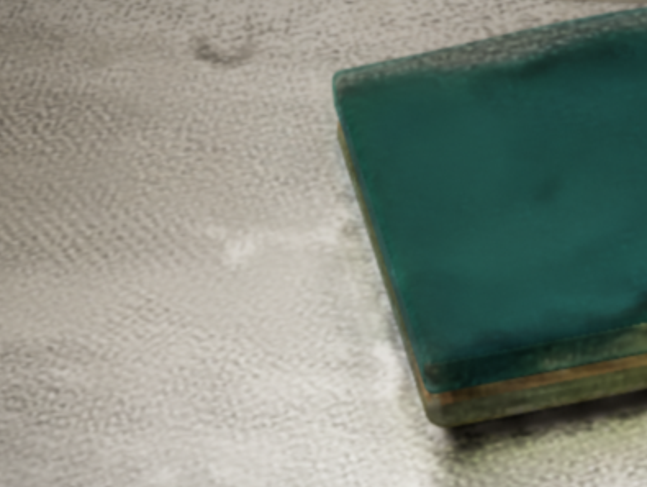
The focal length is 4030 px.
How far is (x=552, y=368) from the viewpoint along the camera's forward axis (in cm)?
55.3

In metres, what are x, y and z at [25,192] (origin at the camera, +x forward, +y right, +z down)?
(0.622, -0.046, -0.008)

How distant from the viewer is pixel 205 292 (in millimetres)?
596

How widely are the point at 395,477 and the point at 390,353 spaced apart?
28mm

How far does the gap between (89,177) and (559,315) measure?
100 millimetres

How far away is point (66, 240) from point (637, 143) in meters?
0.089

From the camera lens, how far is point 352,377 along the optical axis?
1.889 ft

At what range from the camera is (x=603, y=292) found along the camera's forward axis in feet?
1.827

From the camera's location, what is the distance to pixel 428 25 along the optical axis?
2.124 ft

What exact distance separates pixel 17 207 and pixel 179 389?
55mm

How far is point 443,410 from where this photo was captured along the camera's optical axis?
0.553 metres

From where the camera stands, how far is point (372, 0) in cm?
65.5

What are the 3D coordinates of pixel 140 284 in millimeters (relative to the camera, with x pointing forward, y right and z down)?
(599, -27, 6)

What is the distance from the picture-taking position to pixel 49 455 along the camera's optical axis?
569mm

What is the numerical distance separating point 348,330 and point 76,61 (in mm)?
89

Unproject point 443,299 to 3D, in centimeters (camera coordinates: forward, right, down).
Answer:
(55.9, 1.7, 0.8)

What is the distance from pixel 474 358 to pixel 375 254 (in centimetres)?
4.1

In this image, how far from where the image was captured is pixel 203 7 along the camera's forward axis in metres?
0.659
